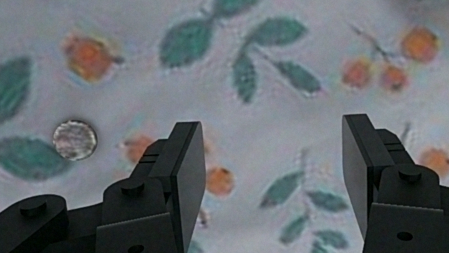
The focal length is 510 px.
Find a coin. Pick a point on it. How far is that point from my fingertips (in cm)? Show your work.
Where the fingertips would meet: pixel (273, 155), depth ≈ 15.0 cm
Coin: pixel (75, 145), depth ≈ 29.9 cm
Ahead = object depth - fingertip depth = 29.9 - 15.0 = 14.9 cm
Right of the fingertips ≈ -11.9 cm
Down from the fingertips ≈ 2.5 cm
Total distance = √(ahead² + right² + down²) = √(14.9² + (-11.9)² + 2.5²) = 19.2 cm
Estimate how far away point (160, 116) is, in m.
0.300
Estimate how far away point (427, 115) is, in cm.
31.0
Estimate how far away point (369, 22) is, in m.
0.295
